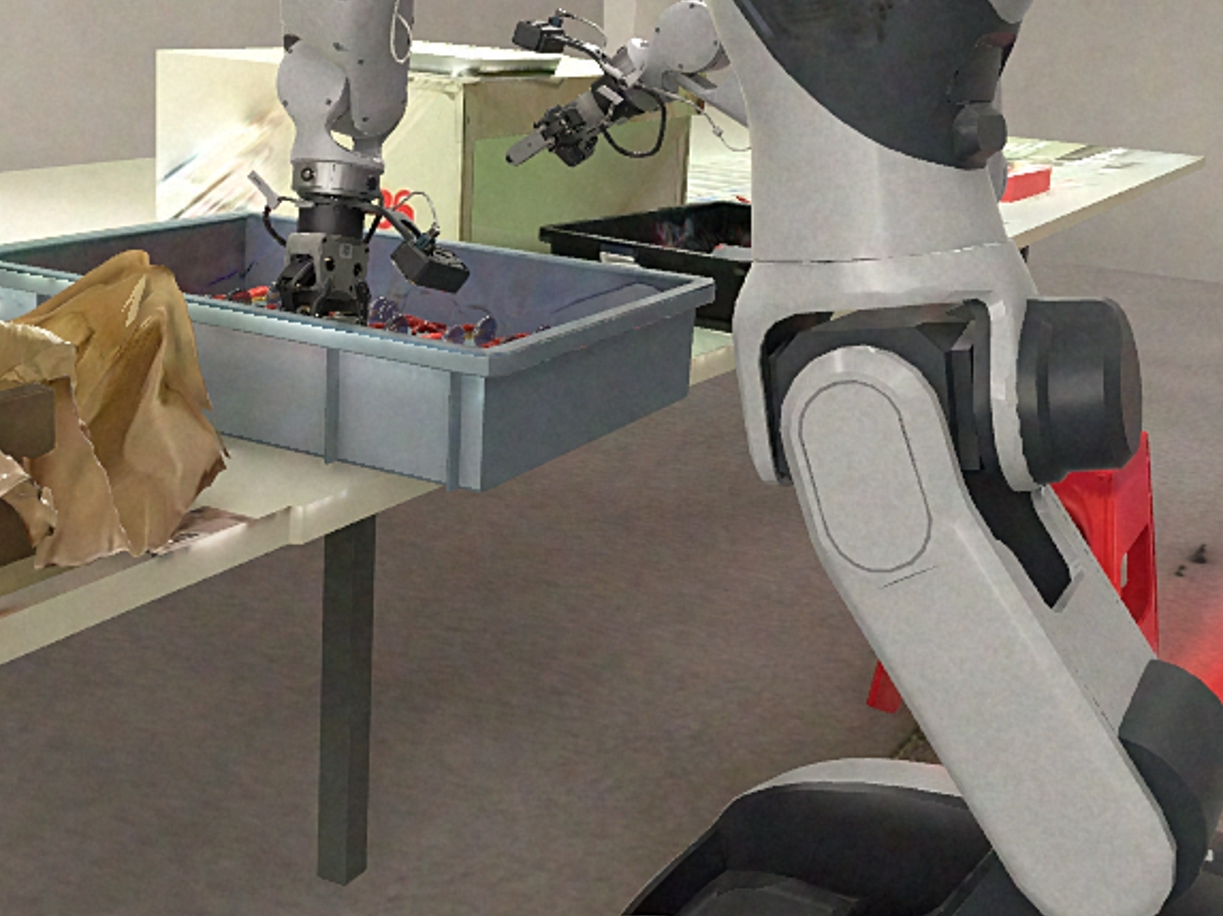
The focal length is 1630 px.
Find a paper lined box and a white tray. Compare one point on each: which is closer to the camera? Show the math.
Paper lined box: at (26, 481), depth ~ 96.4 cm
White tray: at (449, 56), depth ~ 191.1 cm
Compare the depths: 96.4 < 191.1
Answer: paper lined box
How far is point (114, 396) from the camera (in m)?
1.208
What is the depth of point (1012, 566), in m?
1.308
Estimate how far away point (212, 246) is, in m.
1.804
